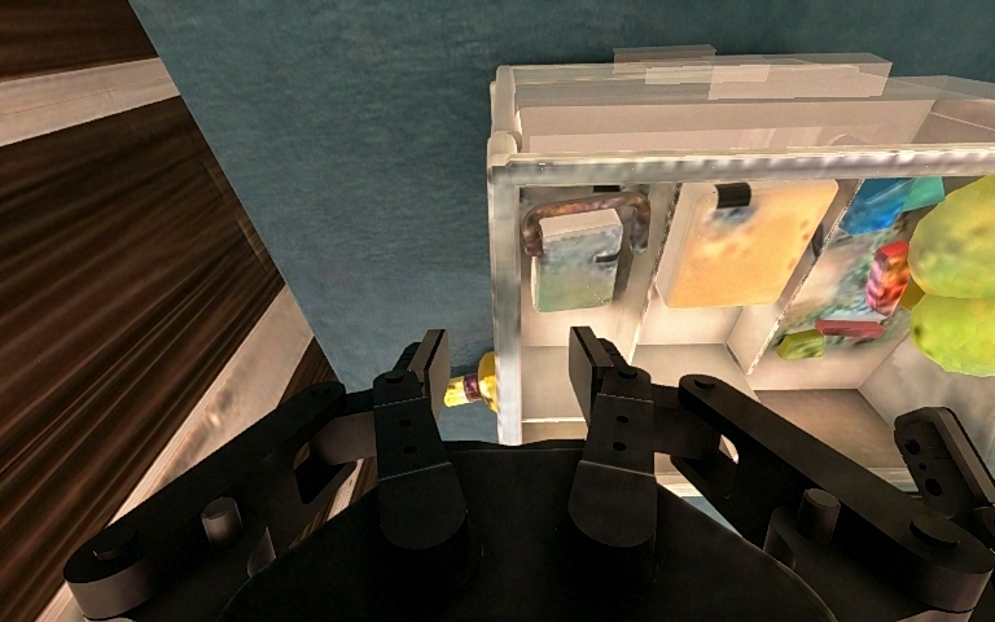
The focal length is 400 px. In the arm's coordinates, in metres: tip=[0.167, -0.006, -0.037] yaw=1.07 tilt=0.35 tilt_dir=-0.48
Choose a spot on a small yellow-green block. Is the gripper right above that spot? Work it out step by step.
Small yellow-green block: pixel (814, 338)
Where the gripper would land: (506, 291)
Offset right in the image ≈ 0.149 m
Offset up in the image ≈ -0.029 m
Image right, in the arm's axes = (cos(yaw), sin(yaw)) = (cos(1.07), sin(1.07)) = (0.480, 0.877)
Image up, in the arm's axes = (-sin(yaw), cos(yaw)) = (-0.877, 0.480)
Move = offset right × image right + offset up × image up = 0.149 × (0.480, 0.877) + (-0.029) × (-0.877, 0.480) = (0.097, 0.117) m
Target = tip + move = (0.167, -0.006) + (0.097, 0.117) = (0.264, 0.111) m
Length of the move = √(0.097² + 0.117²) = 0.152 m
Lined up (within 0.02 m)? 0.152 ≥ 0.02, so no
